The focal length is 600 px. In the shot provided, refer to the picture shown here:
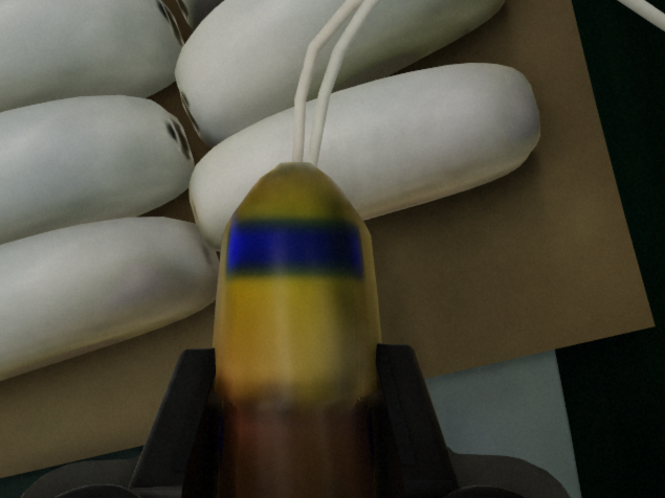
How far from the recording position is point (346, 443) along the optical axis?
7.5cm

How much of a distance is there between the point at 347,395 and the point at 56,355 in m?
0.106

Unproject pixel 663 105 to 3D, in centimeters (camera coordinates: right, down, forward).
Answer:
(10.4, -4.5, 20.0)

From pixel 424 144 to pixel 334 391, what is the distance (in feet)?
0.252

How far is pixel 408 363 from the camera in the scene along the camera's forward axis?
0.291ft

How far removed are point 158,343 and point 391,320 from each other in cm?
6.6

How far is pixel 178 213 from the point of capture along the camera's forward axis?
17.1cm

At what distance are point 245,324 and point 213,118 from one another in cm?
9.0

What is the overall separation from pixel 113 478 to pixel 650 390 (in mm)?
176

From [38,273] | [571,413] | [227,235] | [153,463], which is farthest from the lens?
[571,413]

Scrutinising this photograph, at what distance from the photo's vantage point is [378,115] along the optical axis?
0.136m

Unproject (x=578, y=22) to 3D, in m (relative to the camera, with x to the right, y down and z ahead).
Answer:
(0.078, -0.071, 0.202)

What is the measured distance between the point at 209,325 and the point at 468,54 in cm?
10.7

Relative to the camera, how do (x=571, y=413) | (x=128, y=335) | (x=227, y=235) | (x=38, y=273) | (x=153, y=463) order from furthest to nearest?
(x=571, y=413)
(x=128, y=335)
(x=38, y=273)
(x=227, y=235)
(x=153, y=463)

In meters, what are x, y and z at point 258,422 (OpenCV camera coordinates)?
(-0.010, 0.022, 0.075)

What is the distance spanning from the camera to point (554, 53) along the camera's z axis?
179 millimetres

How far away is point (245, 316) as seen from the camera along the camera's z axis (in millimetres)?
79

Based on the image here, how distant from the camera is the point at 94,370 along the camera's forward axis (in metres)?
0.166

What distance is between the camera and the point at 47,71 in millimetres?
145

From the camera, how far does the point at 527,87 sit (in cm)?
15.1

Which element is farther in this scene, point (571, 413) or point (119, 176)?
point (571, 413)

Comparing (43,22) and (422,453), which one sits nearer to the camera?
(422,453)

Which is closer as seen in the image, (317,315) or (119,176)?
(317,315)
